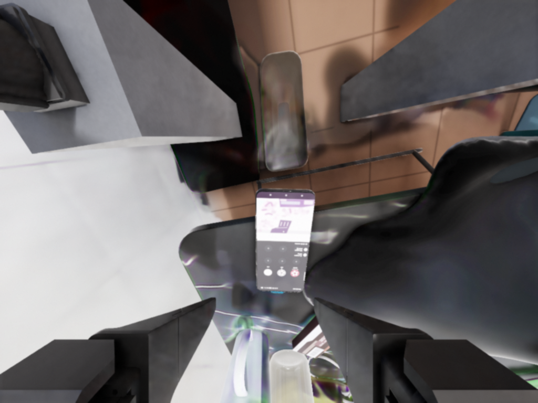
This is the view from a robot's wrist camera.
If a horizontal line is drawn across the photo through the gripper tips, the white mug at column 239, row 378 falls below it.
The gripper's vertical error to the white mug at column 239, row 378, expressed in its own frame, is 5.8 inches down.
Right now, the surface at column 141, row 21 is 13.9 inches from the gripper tips.
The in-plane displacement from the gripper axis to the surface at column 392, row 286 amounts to 7.0 inches right and 1.3 inches down.
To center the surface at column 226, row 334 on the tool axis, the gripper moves 3.1 inches left and 6.7 inches down.
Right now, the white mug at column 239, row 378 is 6.6 inches from the gripper tips.
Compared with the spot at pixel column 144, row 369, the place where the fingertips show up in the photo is higher.
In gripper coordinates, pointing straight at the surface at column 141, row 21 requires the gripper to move up.
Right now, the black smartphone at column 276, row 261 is 3.4 inches from the gripper tips.
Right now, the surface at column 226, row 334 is 9.9 inches from the gripper tips.
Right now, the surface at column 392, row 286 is 7.9 inches from the gripper tips.
